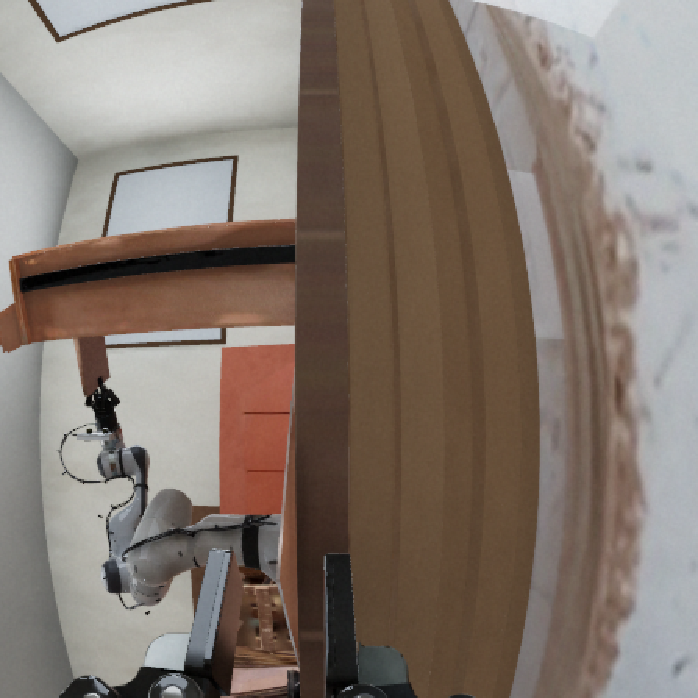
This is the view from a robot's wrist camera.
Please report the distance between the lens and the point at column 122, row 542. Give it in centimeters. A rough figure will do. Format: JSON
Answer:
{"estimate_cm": 93}
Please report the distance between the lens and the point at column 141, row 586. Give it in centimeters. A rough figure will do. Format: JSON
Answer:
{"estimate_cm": 73}
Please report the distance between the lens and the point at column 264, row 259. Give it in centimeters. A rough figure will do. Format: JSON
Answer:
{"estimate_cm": 63}
